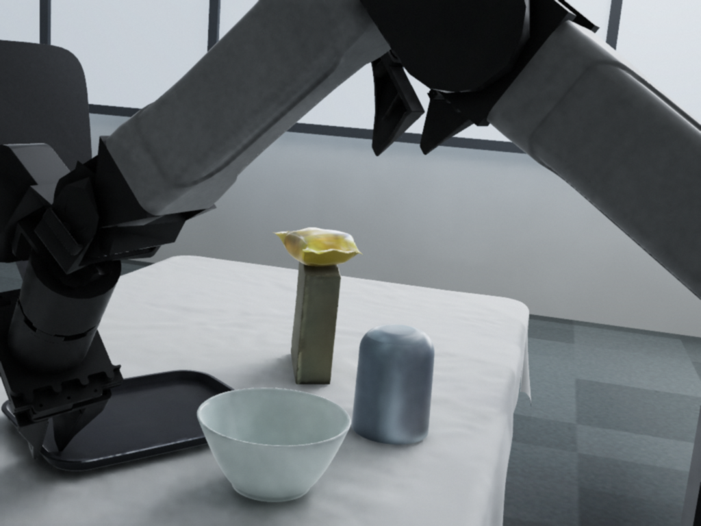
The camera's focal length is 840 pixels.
1. Give me the range from the camera to the tall rectangular box located at (316, 343). Use inches.
34.5
2. Looking at this photo, what's the depth of the yellow snack packet located at (322, 246) (inches)?
33.7
3. What is the range offset of the spot at (222, 333) behind the spot at (245, 83) (inches)?
23.4
4. Need depth of the pale green bowl located at (285, 422) from the camera. Use inches.
27.5
5. What's the straight distance from the blue grey cylinder located at (387, 409) over to the pale green bowl located at (285, 422) (inches)?
3.9
6. what is distance between the yellow snack packet located at (322, 246) and the spot at (40, 359)
Use inches.
13.4
